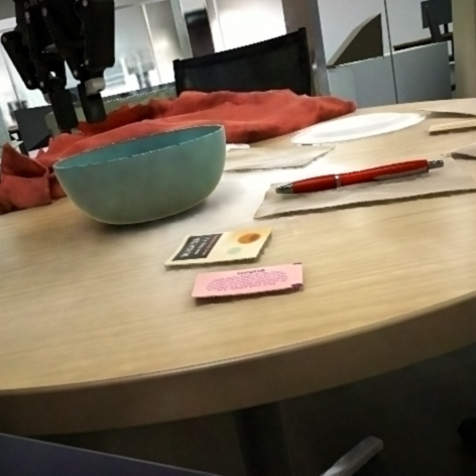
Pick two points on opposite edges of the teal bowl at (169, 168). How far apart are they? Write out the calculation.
Physical span ≈ 14.7 cm
Opposite edges: (68, 196), (224, 160)
Apparent span = sqrt((224 - 68)^2 + (196 - 160)^2) = 160 px
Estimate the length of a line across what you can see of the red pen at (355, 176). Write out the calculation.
Physical span ≈ 13.8 cm
Opposite edges: (275, 190), (443, 162)
Apparent span = sqrt((443 - 275)^2 + (190 - 162)^2) = 170 px
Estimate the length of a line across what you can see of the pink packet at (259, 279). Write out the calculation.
Physical span ≈ 6.2 cm
Opposite edges: (193, 286), (302, 275)
Apparent span = sqrt((302 - 193)^2 + (286 - 275)^2) = 110 px
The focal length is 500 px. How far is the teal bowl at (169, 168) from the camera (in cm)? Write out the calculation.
Depth = focal length * physical span / apparent span = 500 * 14.7 / 160 = 45.9 cm
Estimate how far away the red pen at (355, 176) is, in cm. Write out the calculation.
Depth = focal length * physical span / apparent span = 500 * 13.8 / 170 = 40.6 cm
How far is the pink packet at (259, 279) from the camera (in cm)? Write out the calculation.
Depth = focal length * physical span / apparent span = 500 * 6.2 / 110 = 28.2 cm
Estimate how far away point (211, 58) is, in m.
1.678
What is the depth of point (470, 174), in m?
0.398
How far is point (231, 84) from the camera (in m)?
1.671
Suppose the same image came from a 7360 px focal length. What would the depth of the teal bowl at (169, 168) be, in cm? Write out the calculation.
Depth = focal length * physical span / apparent span = 7360 * 14.7 / 160 = 676.2 cm
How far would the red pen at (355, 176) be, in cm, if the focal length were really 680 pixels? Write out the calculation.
Depth = focal length * physical span / apparent span = 680 * 13.8 / 170 = 55.2 cm
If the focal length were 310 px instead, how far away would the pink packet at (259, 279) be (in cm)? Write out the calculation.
Depth = focal length * physical span / apparent span = 310 * 6.2 / 110 = 17.5 cm
